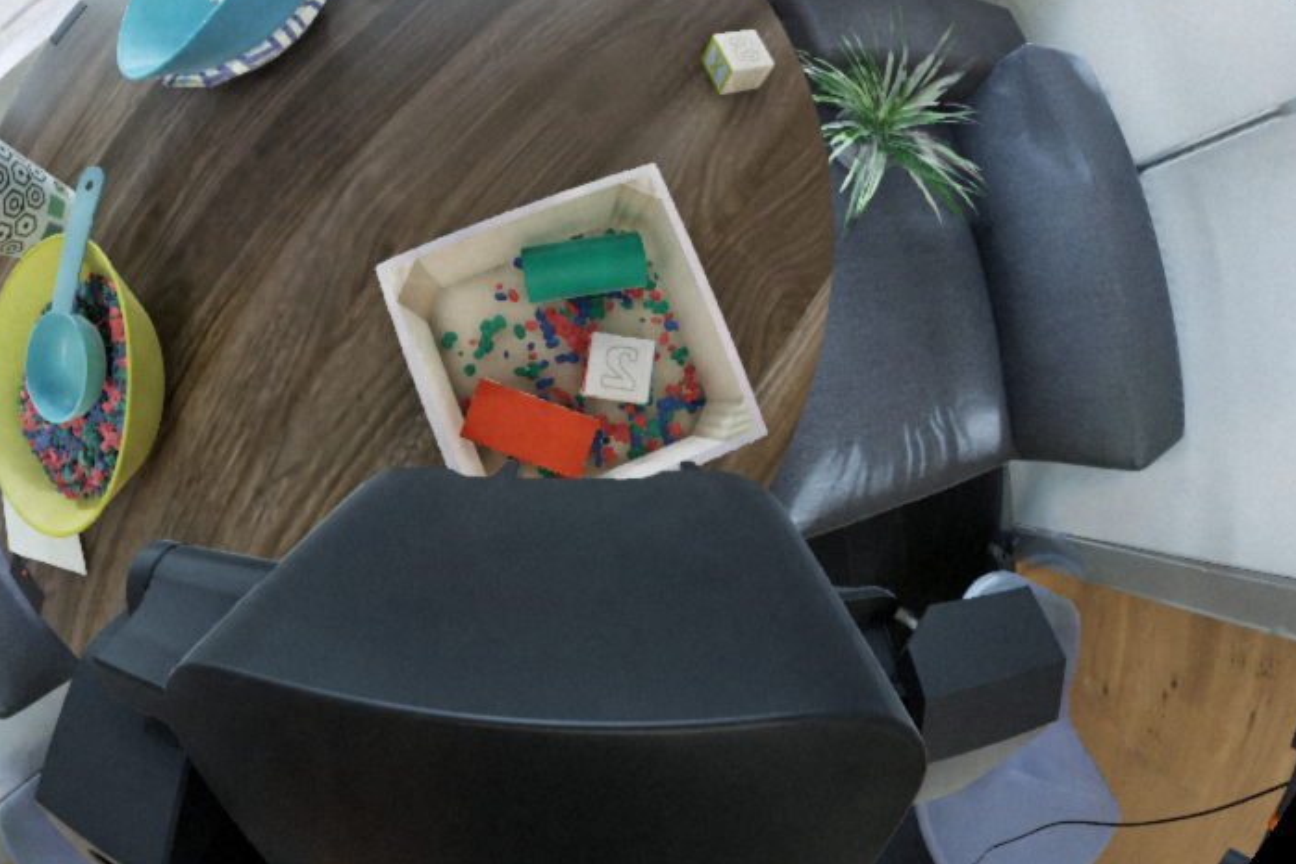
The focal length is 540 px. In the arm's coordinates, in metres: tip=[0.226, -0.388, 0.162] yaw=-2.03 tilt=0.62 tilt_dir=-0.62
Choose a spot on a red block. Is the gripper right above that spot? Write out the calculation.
Red block: pixel (555, 431)
Going straight down, the gripper lands at: (585, 450)
Error right in the picture ≈ -0.014 m
Error up in the picture ≈ 0.009 m
Picture right, in the arm's axes = (cos(yaw), sin(yaw)) = (cos(-2.03), sin(-2.03)) = (-0.443, -0.896)
Picture up, in the arm's axes = (-sin(yaw), cos(yaw)) = (0.896, -0.443)
Move = error right * picture right + error up * picture up = -0.014 * (-0.443, -0.896) + 0.009 * (0.896, -0.443) = (0.014, 0.009) m
Target = tip + move = (0.226, -0.388) + (0.014, 0.009) = (0.240, -0.379) m
Length of the move = sqrt(0.014^2 + 0.009^2) = 0.017 m
Lined up (within 0.02 m)? 0.017 < 0.02, so yes
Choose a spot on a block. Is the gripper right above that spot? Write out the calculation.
Block: pixel (627, 369)
Going straight down, the gripper lands at: (585, 450)
Error right in the picture ≈ 0.019 m
Error up in the picture ≈ 0.037 m
Picture right, in the arm's axes = (cos(yaw), sin(yaw)) = (cos(-2.03), sin(-2.03)) = (-0.443, -0.896)
Picture up, in the arm's axes = (-sin(yaw), cos(yaw)) = (0.896, -0.443)
Move = error right * picture right + error up * picture up = 0.019 * (-0.443, -0.896) + 0.037 * (0.896, -0.443) = (0.025, -0.033) m
Target = tip + move = (0.226, -0.388) + (0.025, -0.033) = (0.251, -0.421) m
Length of the move = sqrt(0.025^2 + (-0.033)^2) = 0.041 m
Lined up (within 0.02 m)? 0.041 >= 0.02, so no
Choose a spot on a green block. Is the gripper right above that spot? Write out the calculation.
Green block: pixel (605, 253)
Going straight down, the gripper lands at: (585, 450)
Error right in the picture ≈ 0.008 m
Error up in the picture ≈ 0.093 m
Picture right, in the arm's axes = (cos(yaw), sin(yaw)) = (cos(-2.03), sin(-2.03)) = (-0.443, -0.896)
Picture up, in the arm's axes = (-sin(yaw), cos(yaw)) = (0.896, -0.443)
Move = error right * picture right + error up * picture up = 0.008 * (-0.443, -0.896) + 0.093 * (0.896, -0.443) = (0.080, -0.048) m
Target = tip + move = (0.226, -0.388) + (0.080, -0.048) = (0.306, -0.436) m
Length of the move = sqrt(0.080^2 + (-0.048)^2) = 0.093 m
Lined up (within 0.02 m)? 0.093 >= 0.02, so no
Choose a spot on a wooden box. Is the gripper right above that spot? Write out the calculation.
Wooden box: pixel (419, 286)
Going straight down, the gripper lands at: (585, 450)
Error right in the picture ≈ -0.077 m
Error up in the picture ≈ 0.075 m
Picture right, in the arm's axes = (cos(yaw), sin(yaw)) = (cos(-2.03), sin(-2.03)) = (-0.443, -0.896)
Picture up, in the arm's axes = (-sin(yaw), cos(yaw)) = (0.896, -0.443)
Move = error right * picture right + error up * picture up = -0.077 * (-0.443, -0.896) + 0.075 * (0.896, -0.443) = (0.101, 0.036) m
Target = tip + move = (0.226, -0.388) + (0.101, 0.036) = (0.327, -0.352) m
Length of the move = sqrt(0.101^2 + 0.036^2) = 0.107 m
Lined up (within 0.02 m)? 0.107 >= 0.02, so no
